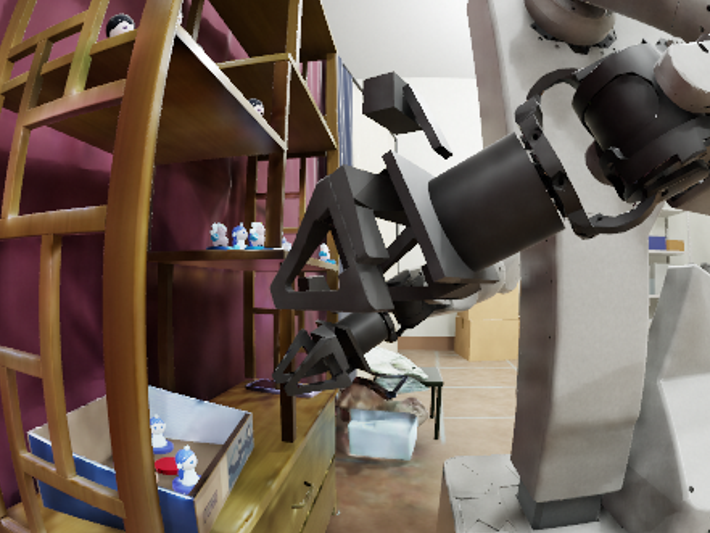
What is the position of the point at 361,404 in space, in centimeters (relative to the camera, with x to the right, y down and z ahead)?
(2.6, 52.2, 145.3)

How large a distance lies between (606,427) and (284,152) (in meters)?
0.61

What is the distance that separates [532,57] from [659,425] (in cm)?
57.7

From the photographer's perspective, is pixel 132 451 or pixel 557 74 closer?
pixel 557 74

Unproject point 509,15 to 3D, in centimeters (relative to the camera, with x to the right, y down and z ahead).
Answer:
(23.9, -38.3, 50.0)

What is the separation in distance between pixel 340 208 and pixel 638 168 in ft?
0.45

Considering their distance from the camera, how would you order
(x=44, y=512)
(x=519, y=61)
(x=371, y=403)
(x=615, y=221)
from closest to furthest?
(x=615, y=221) < (x=44, y=512) < (x=519, y=61) < (x=371, y=403)

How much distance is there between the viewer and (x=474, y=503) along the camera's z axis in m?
0.60

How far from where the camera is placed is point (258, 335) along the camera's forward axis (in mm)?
1150

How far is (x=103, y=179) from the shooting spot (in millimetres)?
515

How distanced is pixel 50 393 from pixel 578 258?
0.59m

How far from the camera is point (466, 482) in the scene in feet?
2.24

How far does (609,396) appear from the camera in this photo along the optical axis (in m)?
0.46

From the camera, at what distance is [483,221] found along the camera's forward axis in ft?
0.60

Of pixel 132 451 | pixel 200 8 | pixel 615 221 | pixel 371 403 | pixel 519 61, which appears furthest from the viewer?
pixel 371 403

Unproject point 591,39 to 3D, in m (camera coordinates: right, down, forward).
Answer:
(0.361, -0.343, 0.468)

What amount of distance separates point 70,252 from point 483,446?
1.48 metres

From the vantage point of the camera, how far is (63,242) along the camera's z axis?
444mm

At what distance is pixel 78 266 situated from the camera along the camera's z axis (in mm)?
472

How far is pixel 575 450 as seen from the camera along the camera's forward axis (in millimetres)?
473

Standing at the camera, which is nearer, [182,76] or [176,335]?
[182,76]

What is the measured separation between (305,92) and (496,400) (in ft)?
6.27

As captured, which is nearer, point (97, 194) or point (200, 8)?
point (97, 194)
